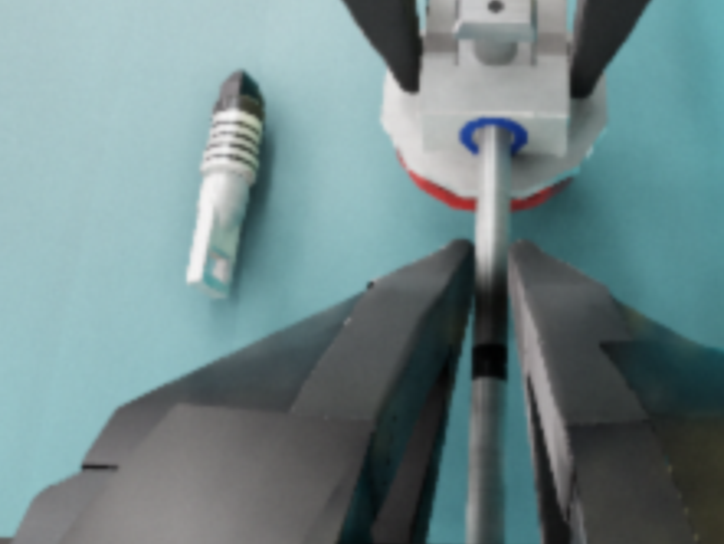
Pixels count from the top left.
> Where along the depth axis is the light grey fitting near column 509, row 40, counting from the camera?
Approx. 0.167 m
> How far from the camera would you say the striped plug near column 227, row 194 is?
Approx. 0.209 m
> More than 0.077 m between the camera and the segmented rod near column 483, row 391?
Yes
